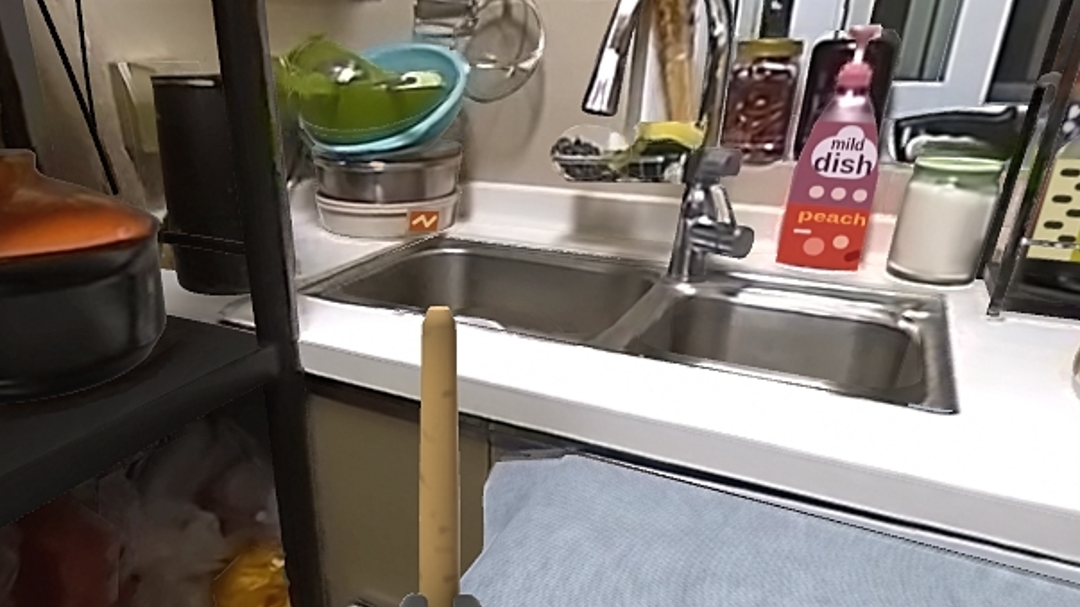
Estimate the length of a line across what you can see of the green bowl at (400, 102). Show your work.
Physical size ≈ 27.8 cm
Opposite edges: (286, 98), (461, 101)
Size in pixels = √((461 - 286)² + (101 - 98)²) = 175 px
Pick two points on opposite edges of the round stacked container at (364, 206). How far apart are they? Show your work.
Physical size ≈ 23.6 cm
Opposite edges: (313, 194), (460, 187)
Size in pixels = √((460 - 313)² + (194 - 187)²) = 147 px
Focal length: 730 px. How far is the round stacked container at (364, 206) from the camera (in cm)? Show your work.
Distance from the camera = focal length × physical size / size in pixels = 730 × 23.6 / 147 = 117.2 cm
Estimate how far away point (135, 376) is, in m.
0.672
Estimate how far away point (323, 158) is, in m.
1.112
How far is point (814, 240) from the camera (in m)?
0.947
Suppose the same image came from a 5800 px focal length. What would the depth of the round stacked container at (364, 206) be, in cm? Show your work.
Distance from the camera = focal length × physical size / size in pixels = 5800 × 23.6 / 147 = 931.2 cm
